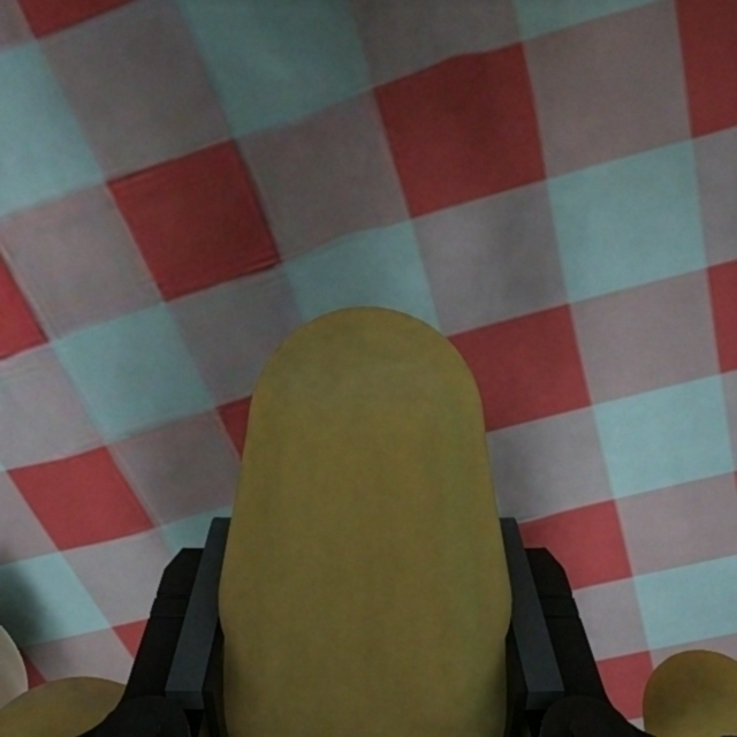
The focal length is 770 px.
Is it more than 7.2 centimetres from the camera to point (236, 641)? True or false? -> True
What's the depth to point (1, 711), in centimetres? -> 15.7
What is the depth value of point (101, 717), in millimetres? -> 149
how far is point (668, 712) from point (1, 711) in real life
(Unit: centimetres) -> 12.9
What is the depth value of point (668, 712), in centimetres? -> 13.5
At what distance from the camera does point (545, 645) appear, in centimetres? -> 11.2
